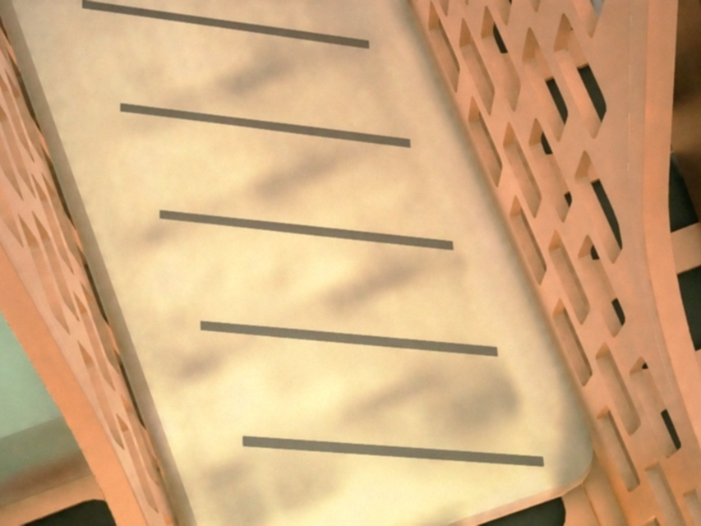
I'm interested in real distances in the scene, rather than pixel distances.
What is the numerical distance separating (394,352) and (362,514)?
31 mm

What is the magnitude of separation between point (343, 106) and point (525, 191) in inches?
1.76

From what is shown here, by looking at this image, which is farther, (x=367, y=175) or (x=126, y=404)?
(x=367, y=175)

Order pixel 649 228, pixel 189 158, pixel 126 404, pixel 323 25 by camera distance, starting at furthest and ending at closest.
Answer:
pixel 323 25
pixel 189 158
pixel 126 404
pixel 649 228

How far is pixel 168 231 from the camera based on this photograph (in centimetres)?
30.1

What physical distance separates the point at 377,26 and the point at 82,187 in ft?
0.233

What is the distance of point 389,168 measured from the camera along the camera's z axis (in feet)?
1.052

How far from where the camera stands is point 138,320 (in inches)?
11.54

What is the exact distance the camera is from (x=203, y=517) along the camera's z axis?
0.931ft

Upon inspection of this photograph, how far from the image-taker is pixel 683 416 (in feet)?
0.786

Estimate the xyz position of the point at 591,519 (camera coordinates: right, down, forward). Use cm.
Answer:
(4.6, 4.9, 31.9)

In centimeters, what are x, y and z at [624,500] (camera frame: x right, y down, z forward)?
(5.1, 4.4, 31.0)

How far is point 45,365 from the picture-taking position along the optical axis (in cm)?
20.1

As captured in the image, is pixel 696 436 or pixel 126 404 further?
pixel 126 404

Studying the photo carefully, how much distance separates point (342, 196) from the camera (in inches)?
12.41

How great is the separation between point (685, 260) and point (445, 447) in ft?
0.221

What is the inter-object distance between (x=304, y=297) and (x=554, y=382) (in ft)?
0.166

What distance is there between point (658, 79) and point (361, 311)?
0.388 feet

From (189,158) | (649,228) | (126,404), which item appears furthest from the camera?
(189,158)

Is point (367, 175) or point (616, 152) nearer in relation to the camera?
point (616, 152)

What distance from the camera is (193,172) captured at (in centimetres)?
30.7

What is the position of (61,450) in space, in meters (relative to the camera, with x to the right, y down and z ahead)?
(-0.051, 0.033, 0.294)

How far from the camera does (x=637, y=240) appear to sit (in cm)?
22.9
